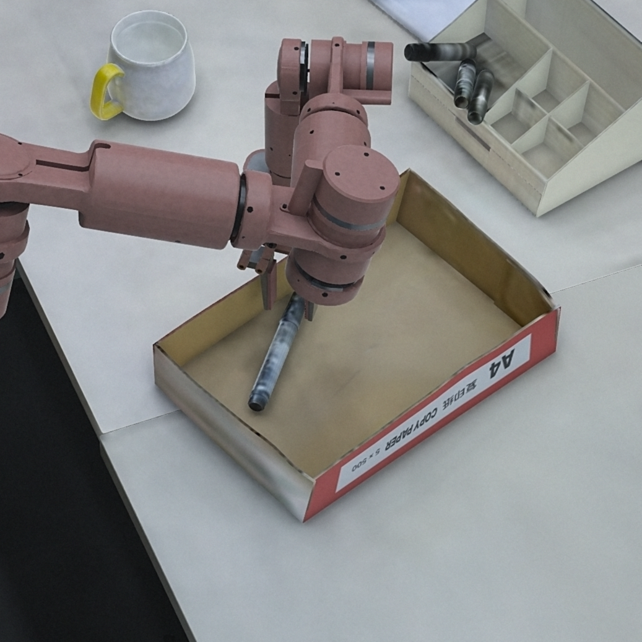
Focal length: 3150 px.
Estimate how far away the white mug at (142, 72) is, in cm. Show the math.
Actual size ≈ 11.5 cm
Edges: (142, 120), (143, 10)
Apparent size = sqrt((143 - 142)^2 + (120 - 10)^2) = 110 px
Distance = focal length * actual size / apparent size = 3150 * 11.5 / 110 = 329.3 cm
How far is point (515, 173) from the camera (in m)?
3.23
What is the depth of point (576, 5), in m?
3.29
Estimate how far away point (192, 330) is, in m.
3.07
